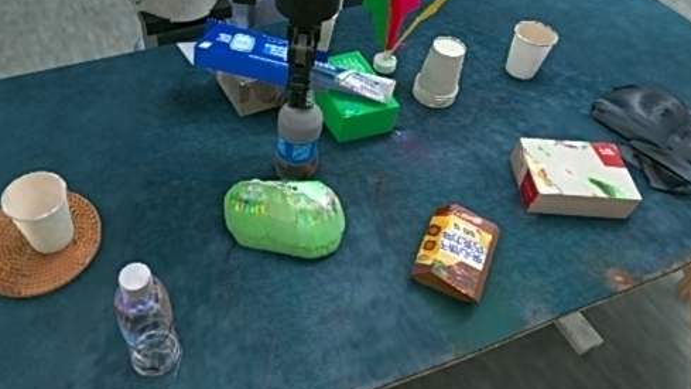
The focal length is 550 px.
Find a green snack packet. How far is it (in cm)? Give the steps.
Position in the image: (314, 205)
Edge pixels: (226, 218), (344, 218)
Size in pixels = 344 - 226 = 118 px
Actual size ≈ 15.7 cm
Depth = focal length × actual size / size in pixels = 550 × 15.7 / 118 = 73.2 cm
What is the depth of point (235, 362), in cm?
62.2
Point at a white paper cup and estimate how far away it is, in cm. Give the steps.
Position in the image: (48, 227)
Edge pixels: (18, 178), (70, 240)
Size in pixels = √((70 - 18)² + (240 - 178)²) = 81 px
Actual size ≈ 10.1 cm
Depth = focal length × actual size / size in pixels = 550 × 10.1 / 81 = 68.6 cm
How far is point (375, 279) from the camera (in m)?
0.708
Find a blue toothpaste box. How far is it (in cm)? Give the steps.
Position in the image: (214, 51)
Edge pixels: (230, 73), (241, 28)
Size in pixels = √((241 - 230)² + (73 - 28)²) = 46 px
Actual size ≈ 7.6 cm
Depth = focal length × actual size / size in pixels = 550 × 7.6 / 46 = 90.9 cm
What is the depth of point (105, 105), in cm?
89.6
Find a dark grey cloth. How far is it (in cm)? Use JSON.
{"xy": [660, 116], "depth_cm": 91.9}
